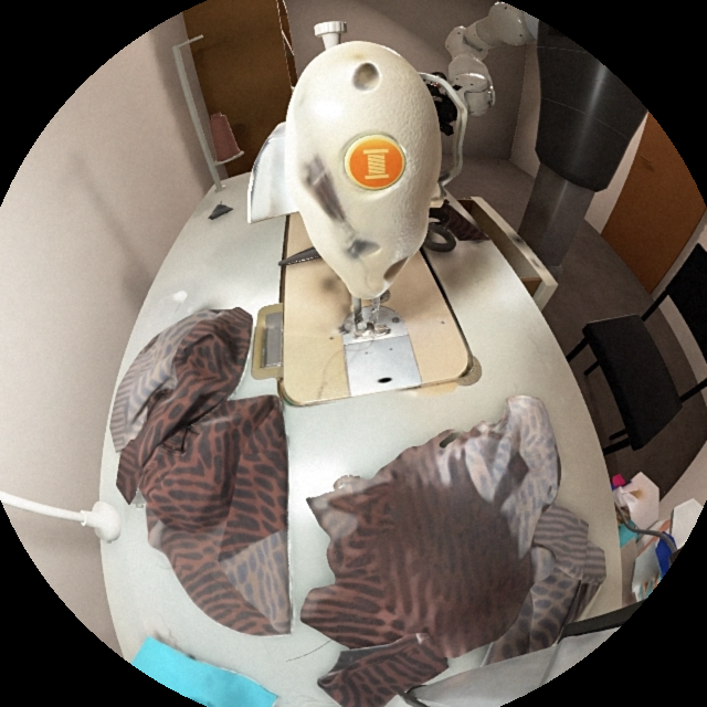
State how much farther from the camera the surface at x=591, y=335 is than the surface at x=386, y=372. Give it in millimetres. Number only.
Answer:
333
How far does the black chair @ x=633, y=345 lie from the point of view of this shot in millimetres? Number only.
Answer:
518
Which is closest to the camera between the surface at x=339, y=71 and the surface at x=328, y=284?
Answer:
surface at x=339, y=71
What's the z-distance of the surface at x=278, y=492 from the camera in millimetres? Number only.
Answer:
179
camera to the surface at x=535, y=545 distance pls
Give it in millimetres. Number only.
Answer:
132
Tell me the distance from the camera to the surface at x=182, y=396. Give it in millimetres. Number only.
Answer:
193
